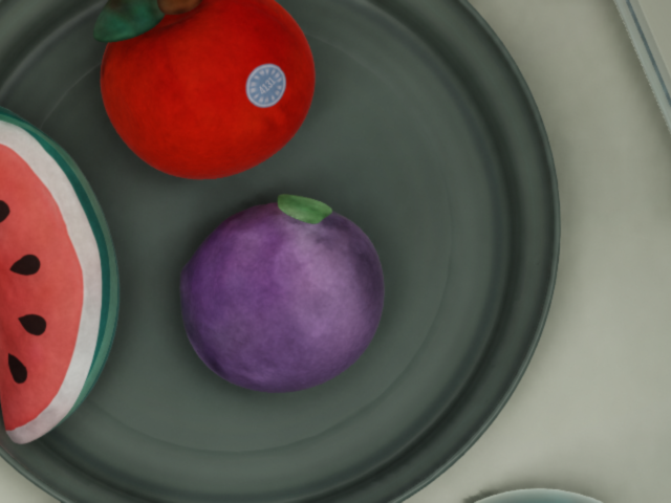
- i need the depth for the red plush apple located at x=213, y=97
- 973 mm
- Estimate the camera's range to the purple plush plum located at x=294, y=254.
- 988 mm
- How far apart, point to point, are pixel x=2, y=33 and the red plush apple located at x=213, y=97?
- 112 mm
